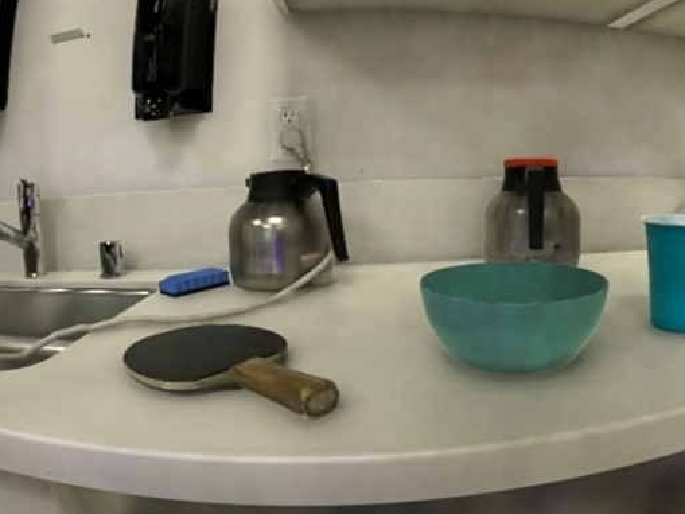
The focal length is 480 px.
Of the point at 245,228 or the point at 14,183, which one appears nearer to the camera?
the point at 245,228

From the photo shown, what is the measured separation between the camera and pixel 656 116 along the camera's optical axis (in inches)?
31.95

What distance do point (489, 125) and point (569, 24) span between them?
27.8 cm

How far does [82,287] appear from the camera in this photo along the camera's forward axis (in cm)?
82.0

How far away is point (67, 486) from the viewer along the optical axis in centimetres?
29.1

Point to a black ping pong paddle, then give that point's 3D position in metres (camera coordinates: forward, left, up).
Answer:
(202,346), at (0.444, 0.136, -0.085)

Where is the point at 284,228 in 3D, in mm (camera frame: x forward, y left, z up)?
(673, 82, 40)

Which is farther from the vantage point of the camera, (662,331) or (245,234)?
(245,234)

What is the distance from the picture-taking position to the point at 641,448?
0.870 ft

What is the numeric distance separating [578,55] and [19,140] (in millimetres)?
1201

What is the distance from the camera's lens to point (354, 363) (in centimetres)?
41.8

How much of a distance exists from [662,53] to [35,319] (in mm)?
1409

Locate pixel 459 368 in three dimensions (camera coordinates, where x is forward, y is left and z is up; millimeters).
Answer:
(390, -97, -95)

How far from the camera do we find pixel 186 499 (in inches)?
11.20

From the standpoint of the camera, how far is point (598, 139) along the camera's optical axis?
0.829 metres

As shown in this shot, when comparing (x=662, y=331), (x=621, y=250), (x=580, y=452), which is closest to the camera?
(x=580, y=452)

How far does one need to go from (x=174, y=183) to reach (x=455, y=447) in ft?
2.539

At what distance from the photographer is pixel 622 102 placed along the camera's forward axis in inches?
31.98

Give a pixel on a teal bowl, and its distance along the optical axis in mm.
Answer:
(466, 306), 347 mm
